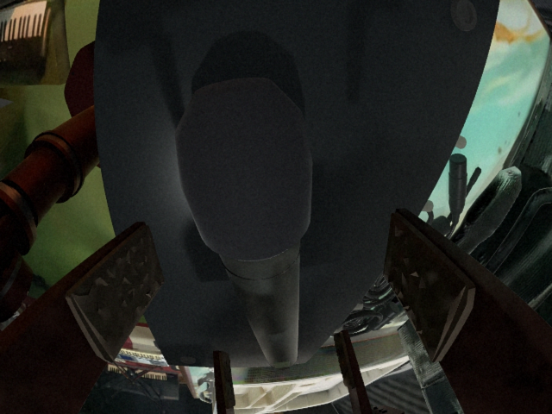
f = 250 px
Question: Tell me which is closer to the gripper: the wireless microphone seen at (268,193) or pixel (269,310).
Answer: wireless microphone seen at (268,193)

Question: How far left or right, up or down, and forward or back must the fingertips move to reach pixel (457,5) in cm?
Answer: 10.2 right, 11.8 up and 4.5 forward

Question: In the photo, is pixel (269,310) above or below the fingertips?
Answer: below

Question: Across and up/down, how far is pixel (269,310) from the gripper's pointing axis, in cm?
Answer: 0.2 left and 6.2 down

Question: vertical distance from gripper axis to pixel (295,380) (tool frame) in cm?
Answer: 37.0 down

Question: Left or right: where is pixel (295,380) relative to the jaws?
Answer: right

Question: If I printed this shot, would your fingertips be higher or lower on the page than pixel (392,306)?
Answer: higher

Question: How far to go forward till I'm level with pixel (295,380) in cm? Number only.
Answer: 17.3

